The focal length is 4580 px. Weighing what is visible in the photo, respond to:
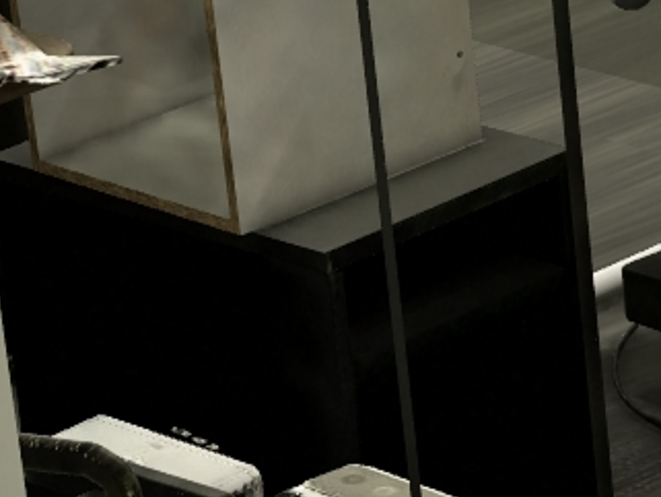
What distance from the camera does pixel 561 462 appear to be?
4.314m

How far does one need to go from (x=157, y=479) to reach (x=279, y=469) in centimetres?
95.9

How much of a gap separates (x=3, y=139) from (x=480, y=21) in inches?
50.41

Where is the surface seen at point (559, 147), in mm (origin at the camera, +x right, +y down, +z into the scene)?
(211, -93, 4226)

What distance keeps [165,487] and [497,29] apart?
3.054 metres

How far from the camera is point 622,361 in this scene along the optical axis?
5041mm

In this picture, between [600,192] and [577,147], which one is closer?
[577,147]

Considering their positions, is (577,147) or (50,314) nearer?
(577,147)

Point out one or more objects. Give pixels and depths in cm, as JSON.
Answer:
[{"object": "crumpled packaging", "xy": [21, 62], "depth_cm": 385.1}]

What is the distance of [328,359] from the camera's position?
4.079 meters

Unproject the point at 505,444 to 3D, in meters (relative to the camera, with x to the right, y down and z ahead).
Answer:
(0.163, 0.182, 4.257)

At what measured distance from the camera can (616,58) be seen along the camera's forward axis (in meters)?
6.047

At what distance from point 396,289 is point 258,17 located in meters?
1.056

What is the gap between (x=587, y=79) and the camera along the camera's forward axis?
597.9 centimetres

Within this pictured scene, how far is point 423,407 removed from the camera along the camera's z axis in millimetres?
4172

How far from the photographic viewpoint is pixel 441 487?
4.211 meters

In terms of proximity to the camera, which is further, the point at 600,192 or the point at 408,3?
the point at 600,192

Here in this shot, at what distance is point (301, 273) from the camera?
4069 mm
